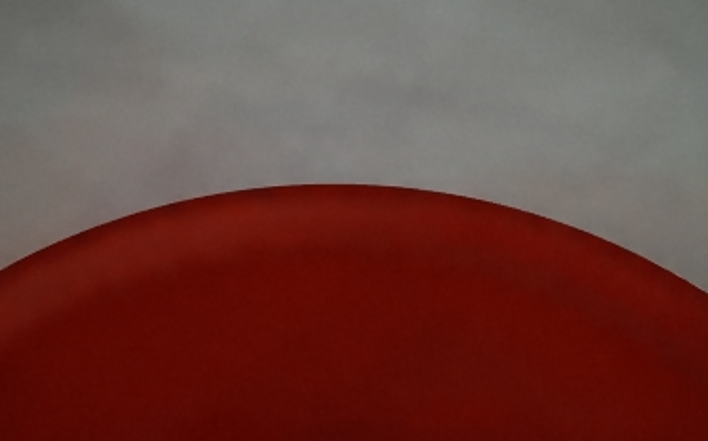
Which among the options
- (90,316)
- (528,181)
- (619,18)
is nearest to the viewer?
(90,316)

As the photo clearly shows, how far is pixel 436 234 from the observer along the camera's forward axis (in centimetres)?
12.8

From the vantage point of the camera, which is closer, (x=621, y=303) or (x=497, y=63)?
(x=621, y=303)

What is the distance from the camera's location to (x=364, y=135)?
21.8 cm

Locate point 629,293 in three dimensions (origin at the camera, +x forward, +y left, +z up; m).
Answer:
(0.124, -0.030, -0.008)

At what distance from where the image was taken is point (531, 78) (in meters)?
0.229

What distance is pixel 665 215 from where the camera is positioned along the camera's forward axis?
21.2 cm

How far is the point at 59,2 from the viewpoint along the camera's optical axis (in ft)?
0.767

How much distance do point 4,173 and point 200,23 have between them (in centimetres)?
5.2

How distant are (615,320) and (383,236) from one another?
2.7 centimetres

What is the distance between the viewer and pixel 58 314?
0.396ft

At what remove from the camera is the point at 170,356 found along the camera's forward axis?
0.119 meters

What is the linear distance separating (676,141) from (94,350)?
0.140m

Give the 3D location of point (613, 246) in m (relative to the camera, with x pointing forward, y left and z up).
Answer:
(0.126, -0.029, -0.003)

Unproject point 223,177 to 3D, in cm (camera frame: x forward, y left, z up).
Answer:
(21.1, 2.4, 0.8)

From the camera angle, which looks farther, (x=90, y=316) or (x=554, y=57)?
(x=554, y=57)

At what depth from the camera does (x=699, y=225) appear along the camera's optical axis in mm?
211

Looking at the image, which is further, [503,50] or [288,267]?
[503,50]

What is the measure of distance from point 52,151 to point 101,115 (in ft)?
0.041

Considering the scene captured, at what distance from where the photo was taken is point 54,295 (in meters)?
0.121

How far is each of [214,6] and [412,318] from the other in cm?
13.1

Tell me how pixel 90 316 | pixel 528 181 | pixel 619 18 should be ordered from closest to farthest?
pixel 90 316, pixel 528 181, pixel 619 18

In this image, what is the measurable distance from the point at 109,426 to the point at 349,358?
26mm
